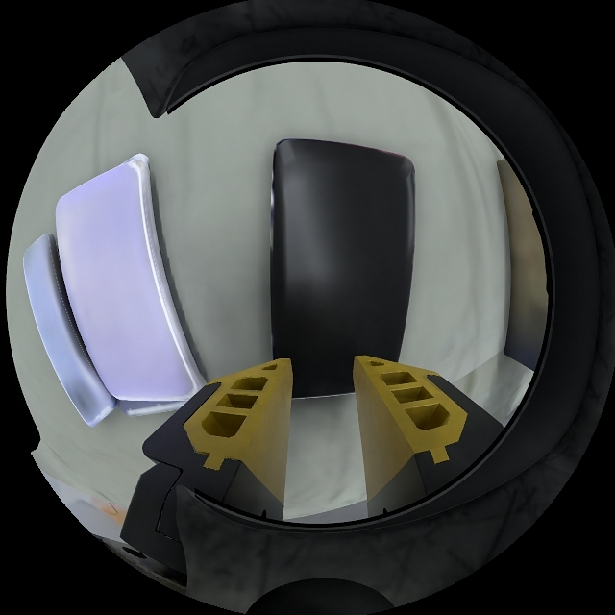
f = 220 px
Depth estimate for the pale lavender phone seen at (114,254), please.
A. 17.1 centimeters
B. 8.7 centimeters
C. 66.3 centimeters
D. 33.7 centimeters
B. 8.7 centimeters
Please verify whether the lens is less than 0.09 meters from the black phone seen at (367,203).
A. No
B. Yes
A. No
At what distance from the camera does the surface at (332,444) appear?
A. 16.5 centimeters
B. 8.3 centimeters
A. 16.5 centimeters
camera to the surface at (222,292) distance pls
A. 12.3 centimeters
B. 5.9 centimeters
A. 12.3 centimeters
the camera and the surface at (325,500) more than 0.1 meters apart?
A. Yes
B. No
A. Yes
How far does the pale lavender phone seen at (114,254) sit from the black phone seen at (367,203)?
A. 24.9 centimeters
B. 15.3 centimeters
B. 15.3 centimeters
